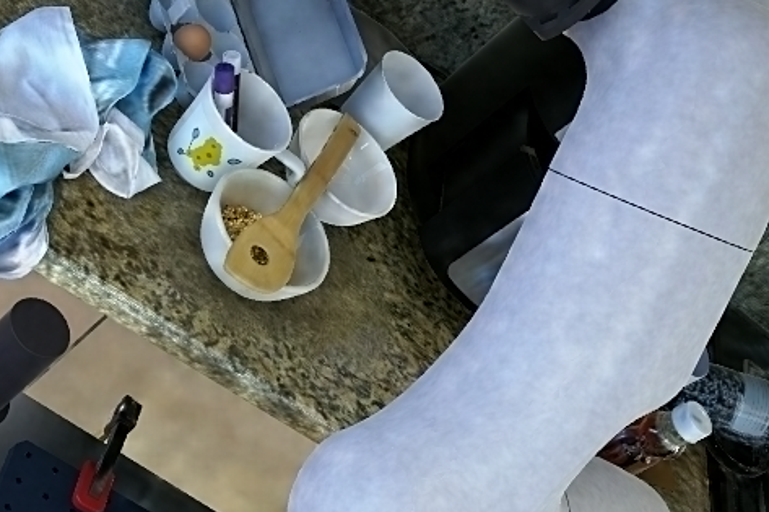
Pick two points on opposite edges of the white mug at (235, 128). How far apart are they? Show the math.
Real span ~ 11.3 cm
Endpoints: (170, 132), (290, 125)
Span in pixels = sqrt((290 - 170)**2 + (132 - 125)**2) = 120 px
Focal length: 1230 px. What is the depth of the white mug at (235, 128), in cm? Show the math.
Distance from the camera = focal length * real span / span in pixels = 1230 * 11.3 / 120 = 115.8 cm
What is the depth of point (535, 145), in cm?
140.4
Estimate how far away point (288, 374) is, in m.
1.140
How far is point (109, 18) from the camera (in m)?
1.206
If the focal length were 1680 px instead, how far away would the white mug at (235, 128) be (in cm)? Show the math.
Distance from the camera = focal length * real span / span in pixels = 1680 * 11.3 / 120 = 158.2 cm
